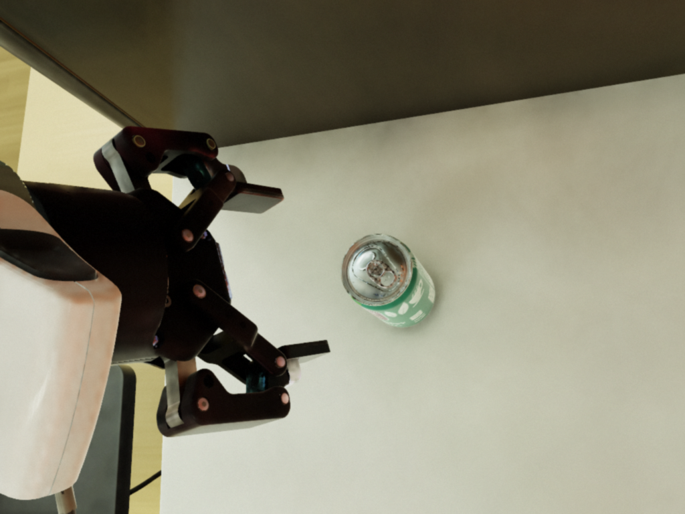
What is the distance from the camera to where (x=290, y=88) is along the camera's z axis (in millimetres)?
549

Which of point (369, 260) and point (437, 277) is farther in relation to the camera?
point (437, 277)

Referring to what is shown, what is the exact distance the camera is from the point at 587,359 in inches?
20.10

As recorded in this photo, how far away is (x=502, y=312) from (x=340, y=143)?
22.1cm

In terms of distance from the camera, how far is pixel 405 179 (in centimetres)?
59.2

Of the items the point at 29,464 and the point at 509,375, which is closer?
the point at 29,464

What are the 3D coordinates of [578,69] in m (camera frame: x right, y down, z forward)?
(0.195, -0.154, 0.533)

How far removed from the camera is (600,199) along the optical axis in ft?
1.765

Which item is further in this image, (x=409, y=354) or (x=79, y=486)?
(x=79, y=486)

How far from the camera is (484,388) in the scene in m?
0.527

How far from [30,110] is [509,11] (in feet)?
5.948

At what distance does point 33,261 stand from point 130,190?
0.125 metres

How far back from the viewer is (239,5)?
0.442 meters

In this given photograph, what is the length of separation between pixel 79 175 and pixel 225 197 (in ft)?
5.350

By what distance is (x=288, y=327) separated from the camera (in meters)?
0.589

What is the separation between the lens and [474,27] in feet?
1.554

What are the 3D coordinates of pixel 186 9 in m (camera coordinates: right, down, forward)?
(-0.107, -0.170, 0.444)
